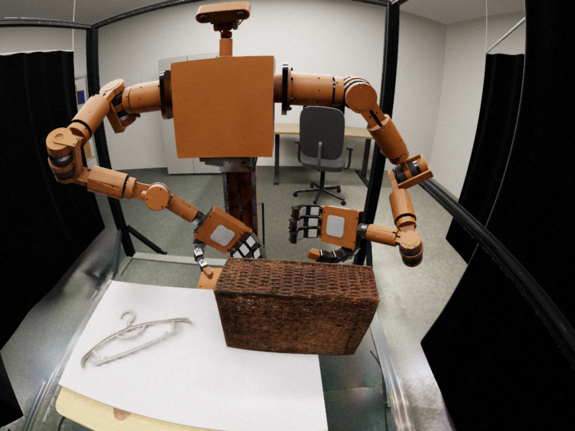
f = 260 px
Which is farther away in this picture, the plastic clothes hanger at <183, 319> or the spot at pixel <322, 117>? spot at pixel <322, 117>
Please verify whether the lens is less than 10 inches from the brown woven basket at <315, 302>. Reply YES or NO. NO
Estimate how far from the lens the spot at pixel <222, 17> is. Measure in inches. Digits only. 21.4
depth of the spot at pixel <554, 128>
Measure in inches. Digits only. 18.4
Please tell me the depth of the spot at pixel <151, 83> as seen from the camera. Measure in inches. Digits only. 25.6
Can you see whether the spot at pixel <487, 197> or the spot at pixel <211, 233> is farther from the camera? spot at pixel <487, 197>
